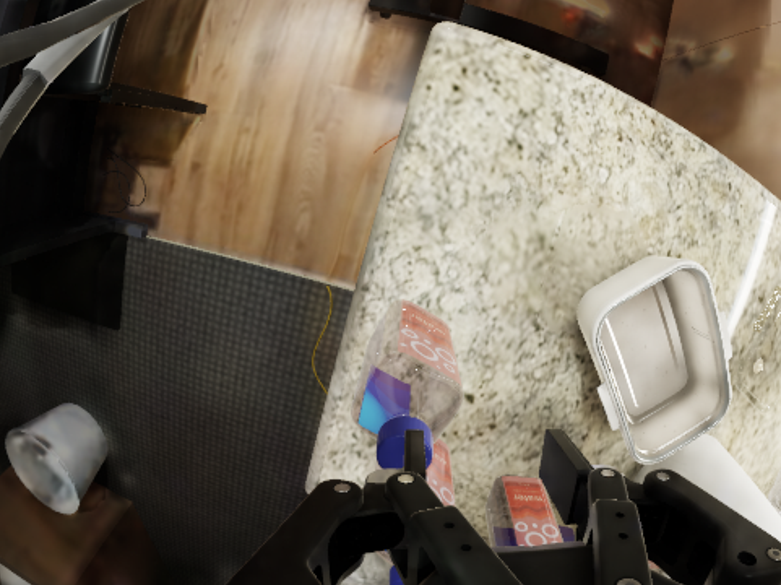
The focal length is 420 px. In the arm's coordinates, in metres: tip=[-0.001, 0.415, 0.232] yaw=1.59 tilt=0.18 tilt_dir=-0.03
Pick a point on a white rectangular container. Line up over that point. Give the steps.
White rectangular container: at (643, 342)
Spot straight below the gripper: (447, 301)
Gap right in the image ≈ 0.196 m
Gap up in the image ≈ -0.031 m
Image right, in the arm's axes = (cos(yaw), sin(yaw)) = (cos(1.59), sin(1.59)) = (-0.019, 1.000)
Image up, in the arm's axes = (-sin(yaw), cos(yaw)) = (-1.000, -0.019)
Move = gap right × image right + gap up × image up = 0.196 × (-0.019, 1.000) + (-0.031) × (-1.000, -0.019) = (0.027, 0.197) m
Target = tip + move = (-0.001, 0.415) + (0.027, 0.197) = (0.026, 0.612) m
Distance to move = √(0.027² + 0.197²) = 0.199 m
Lined up before moving (within 0.02 m)? 0.199 ≥ 0.02, so no
